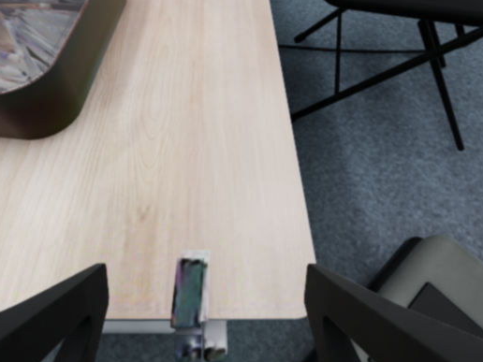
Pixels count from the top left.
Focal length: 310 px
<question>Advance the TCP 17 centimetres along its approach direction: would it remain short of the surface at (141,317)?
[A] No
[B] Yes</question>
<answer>[A]</answer>
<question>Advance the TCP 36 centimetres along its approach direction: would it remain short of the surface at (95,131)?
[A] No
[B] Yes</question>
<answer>[A]</answer>
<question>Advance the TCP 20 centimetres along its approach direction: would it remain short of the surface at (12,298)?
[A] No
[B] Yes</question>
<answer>[A]</answer>
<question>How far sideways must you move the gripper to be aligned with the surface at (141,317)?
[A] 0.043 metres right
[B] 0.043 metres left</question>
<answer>[B]</answer>
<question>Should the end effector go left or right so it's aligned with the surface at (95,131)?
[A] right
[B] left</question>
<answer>[B]</answer>
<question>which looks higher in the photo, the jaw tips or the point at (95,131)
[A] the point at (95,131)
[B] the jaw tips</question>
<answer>[A]</answer>
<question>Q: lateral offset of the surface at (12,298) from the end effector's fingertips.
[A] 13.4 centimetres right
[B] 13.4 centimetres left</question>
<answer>[B]</answer>
